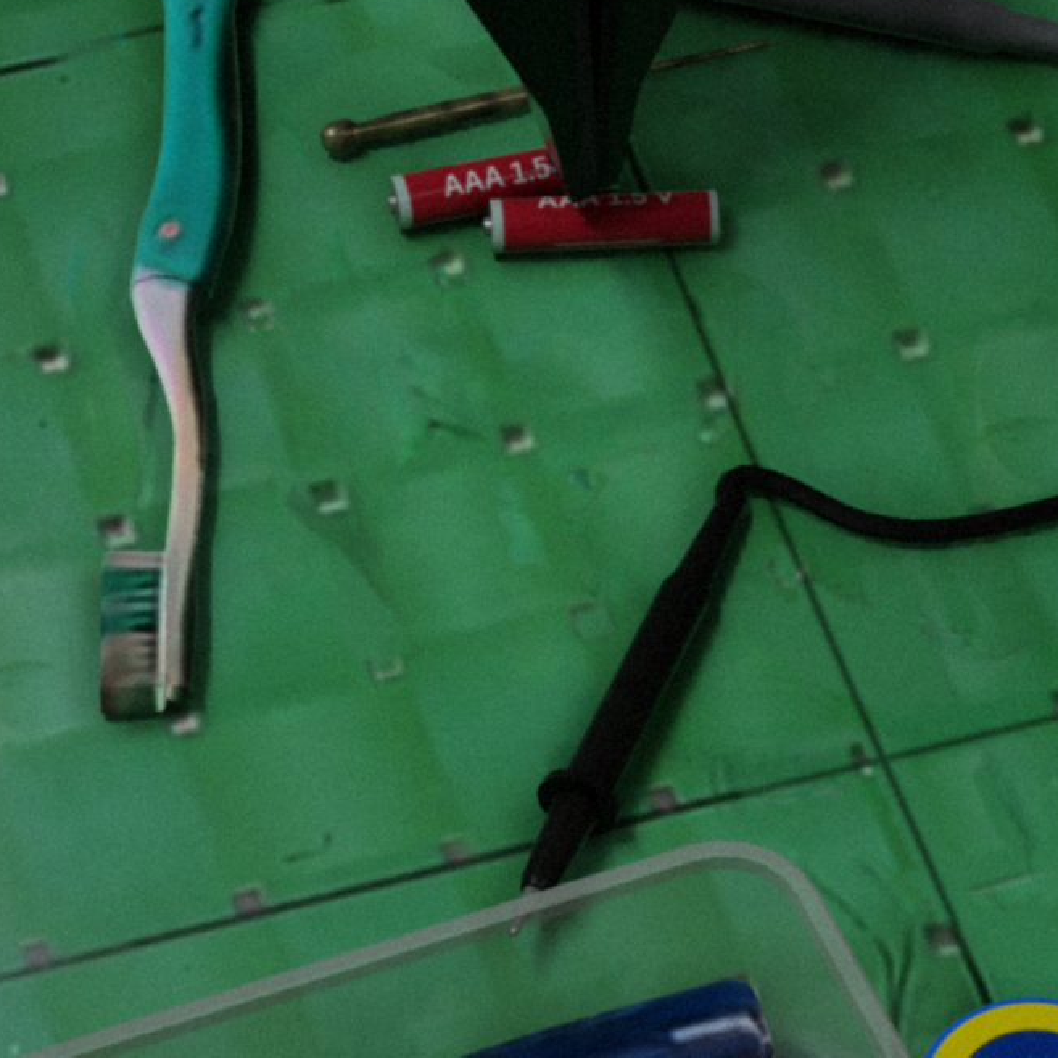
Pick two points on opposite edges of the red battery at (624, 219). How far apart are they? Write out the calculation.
Actual size ≈ 4.4 cm
Edges: (483, 226), (719, 216)
Size in the image = √((719 - 483)² + (226 - 216)²) = 236 px
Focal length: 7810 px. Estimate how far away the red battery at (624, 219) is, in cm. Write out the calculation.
Distance = focal length × actual size / size in the image = 7810 × 4.4 / 236 = 145.6 cm
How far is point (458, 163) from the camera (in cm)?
145.2
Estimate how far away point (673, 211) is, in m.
1.446
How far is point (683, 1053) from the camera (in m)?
1.313
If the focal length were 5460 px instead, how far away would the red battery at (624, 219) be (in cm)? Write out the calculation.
Distance = focal length × actual size / size in the image = 5460 × 4.4 / 236 = 101.8 cm
